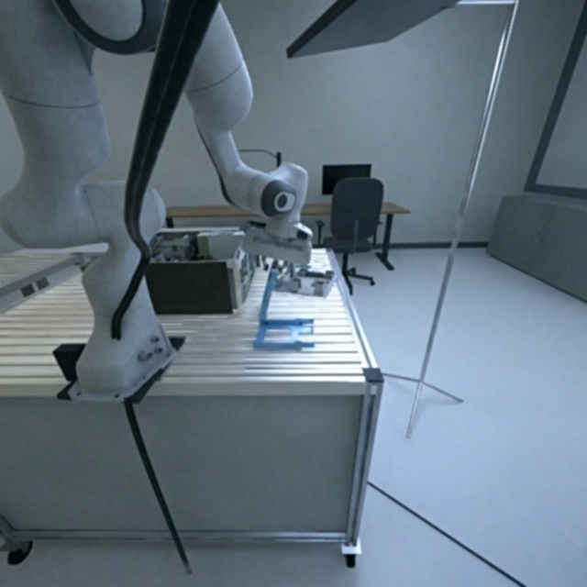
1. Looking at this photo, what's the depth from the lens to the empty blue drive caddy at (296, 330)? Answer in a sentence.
From the viewpoint of this photo, the empty blue drive caddy at (296, 330) is 76.5 cm away.
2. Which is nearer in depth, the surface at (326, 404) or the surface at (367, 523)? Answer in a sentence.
Between the surface at (367, 523) and the surface at (326, 404), the nearer to the camera turns out to be the surface at (326, 404).
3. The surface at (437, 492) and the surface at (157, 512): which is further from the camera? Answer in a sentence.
Between the surface at (437, 492) and the surface at (157, 512), the greater distance from the camera belongs to the surface at (437, 492).
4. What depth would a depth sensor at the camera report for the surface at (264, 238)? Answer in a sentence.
The range from the camera to the surface at (264, 238) is 75.6 cm.
